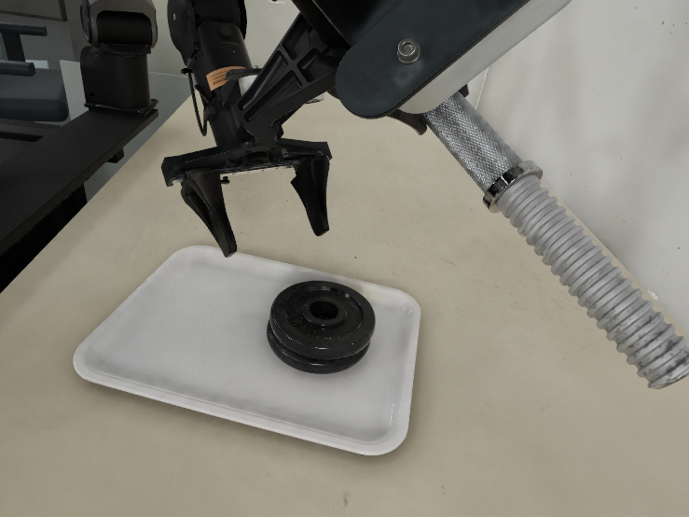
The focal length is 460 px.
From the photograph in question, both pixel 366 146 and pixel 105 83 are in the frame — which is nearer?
pixel 105 83

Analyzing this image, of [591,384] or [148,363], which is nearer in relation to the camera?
[148,363]

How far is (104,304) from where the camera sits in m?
0.427

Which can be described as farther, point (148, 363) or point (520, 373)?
point (520, 373)

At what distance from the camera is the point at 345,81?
0.144 meters

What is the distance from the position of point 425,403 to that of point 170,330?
22.8cm

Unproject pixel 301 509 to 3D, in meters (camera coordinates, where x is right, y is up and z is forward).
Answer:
(-0.027, -0.160, 0.294)

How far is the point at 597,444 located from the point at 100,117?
2.597 feet

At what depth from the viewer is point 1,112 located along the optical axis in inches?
70.14

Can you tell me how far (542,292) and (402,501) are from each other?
12.87 inches

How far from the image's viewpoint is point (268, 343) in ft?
1.329

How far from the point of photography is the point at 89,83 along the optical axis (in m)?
0.728

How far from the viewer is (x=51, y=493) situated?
11.13 inches

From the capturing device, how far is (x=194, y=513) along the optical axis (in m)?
0.283

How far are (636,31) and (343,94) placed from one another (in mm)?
700

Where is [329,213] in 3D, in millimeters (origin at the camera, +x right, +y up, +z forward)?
(-20, 63, 635)

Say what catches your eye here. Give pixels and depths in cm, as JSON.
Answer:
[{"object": "white tray", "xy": [163, 341], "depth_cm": 39.2}, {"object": "black plate", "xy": [314, 296], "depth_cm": 42.8}, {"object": "silver dumbbell bar", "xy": [618, 305], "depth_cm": 19.8}]

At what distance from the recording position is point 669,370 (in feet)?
0.614
